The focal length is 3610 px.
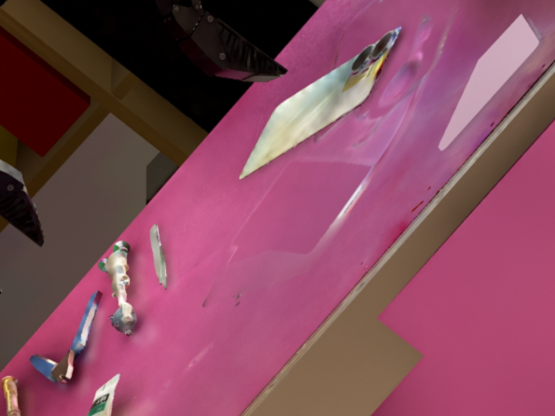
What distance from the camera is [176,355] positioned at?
246.6 centimetres

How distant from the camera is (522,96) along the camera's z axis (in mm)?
2236

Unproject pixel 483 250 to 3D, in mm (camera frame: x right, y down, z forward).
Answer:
(128, 26, 2248)

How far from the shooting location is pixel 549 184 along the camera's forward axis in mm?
2238

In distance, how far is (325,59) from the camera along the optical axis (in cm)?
263.3

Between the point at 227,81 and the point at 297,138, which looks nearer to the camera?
the point at 297,138

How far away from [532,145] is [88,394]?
19.08 inches

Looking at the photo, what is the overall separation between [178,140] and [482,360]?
222.8 centimetres

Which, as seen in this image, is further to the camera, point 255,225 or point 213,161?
point 213,161

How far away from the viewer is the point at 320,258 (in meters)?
2.351

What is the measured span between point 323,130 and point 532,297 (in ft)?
1.028

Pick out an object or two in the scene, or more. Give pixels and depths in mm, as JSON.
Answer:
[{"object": "gold screwdriver", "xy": [8, 383], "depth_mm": 2719}, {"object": "phone back cover", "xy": [298, 128], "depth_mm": 2571}, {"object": "tweezers", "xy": [159, 251], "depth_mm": 2640}]

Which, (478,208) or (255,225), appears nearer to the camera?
(478,208)

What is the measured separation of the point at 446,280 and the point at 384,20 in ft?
1.215

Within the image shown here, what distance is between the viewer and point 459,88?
2345mm

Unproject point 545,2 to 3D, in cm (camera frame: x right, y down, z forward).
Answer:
(17.1, -13.2, 231.6)

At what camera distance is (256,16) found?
3.181 metres

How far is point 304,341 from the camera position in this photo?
2272 millimetres
